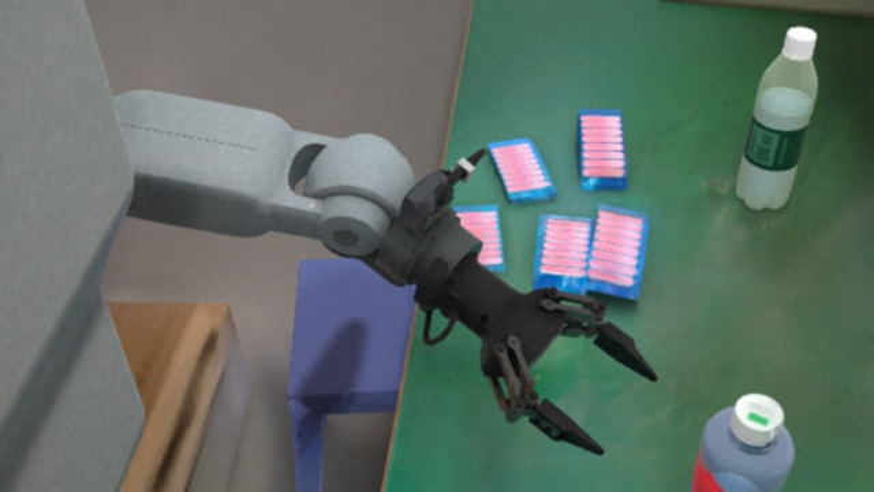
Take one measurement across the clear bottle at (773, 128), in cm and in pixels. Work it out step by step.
Actual span ~ 6.3 cm
Opposite edges: (749, 123), (805, 136)
Span in pixels = sqrt((805 - 749)**2 + (136 - 123)**2) = 57 px
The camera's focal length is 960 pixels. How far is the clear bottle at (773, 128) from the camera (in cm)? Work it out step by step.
Depth = focal length * actual span / span in pixels = 960 * 6.3 / 57 = 106.1 cm
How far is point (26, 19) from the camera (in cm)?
41.2
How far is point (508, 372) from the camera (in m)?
0.733
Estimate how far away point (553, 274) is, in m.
1.072
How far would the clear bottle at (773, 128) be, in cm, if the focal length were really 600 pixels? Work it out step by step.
Depth = focal length * actual span / span in pixels = 600 * 6.3 / 57 = 66.3 cm
